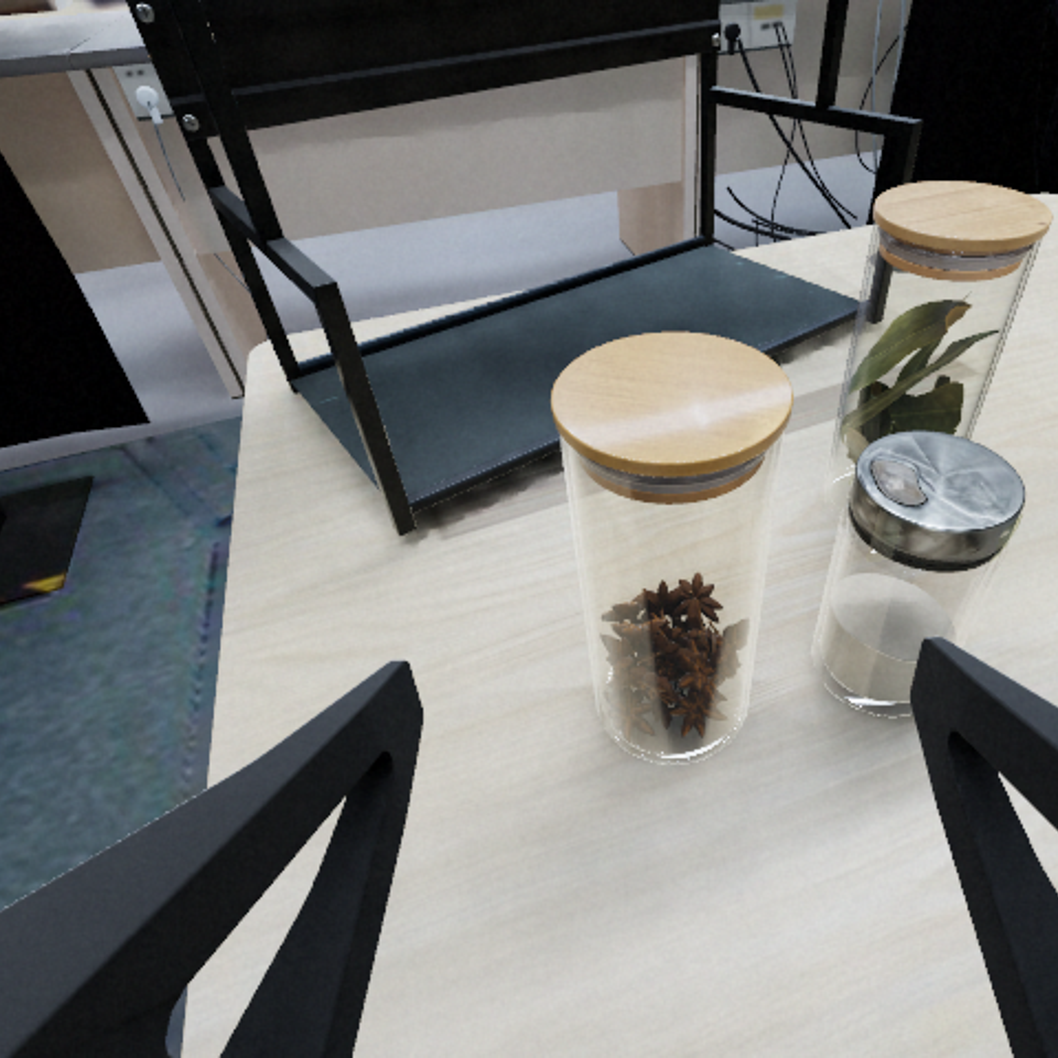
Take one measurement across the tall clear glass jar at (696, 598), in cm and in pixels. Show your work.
Real size ≈ 6.0 cm
Opposite edges: (582, 601), (762, 597)
Apparent size = √((762 − 582)² + (601 − 597)²) = 180 px
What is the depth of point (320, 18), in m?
0.395
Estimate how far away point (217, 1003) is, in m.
0.226
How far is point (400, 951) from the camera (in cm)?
23.5
